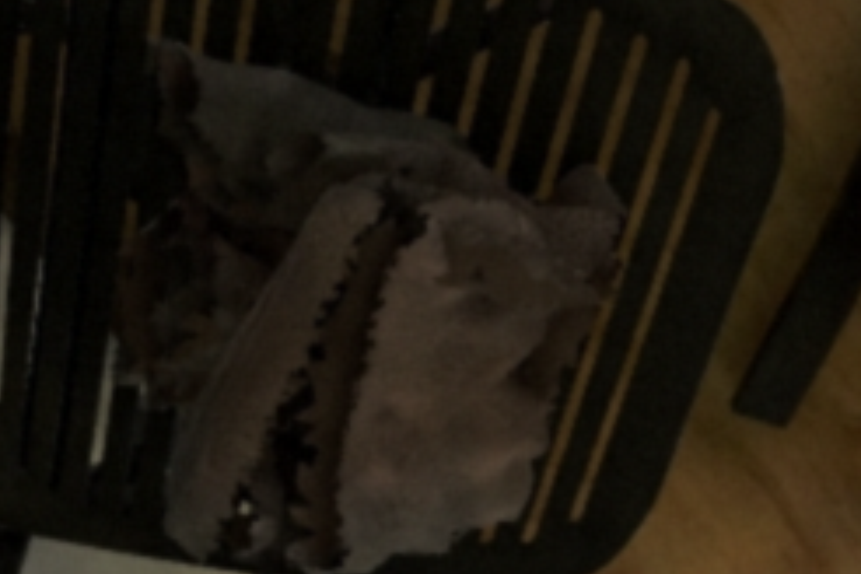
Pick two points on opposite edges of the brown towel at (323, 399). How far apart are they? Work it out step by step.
Actual size ≈ 23.7 cm
Opposite edges: (276, 570), (405, 112)
Size in the image = √((405 - 276)² + (570 - 112)²) = 476 px
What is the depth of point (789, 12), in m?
0.98
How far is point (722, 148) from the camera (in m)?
0.53
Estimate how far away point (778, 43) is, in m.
0.99
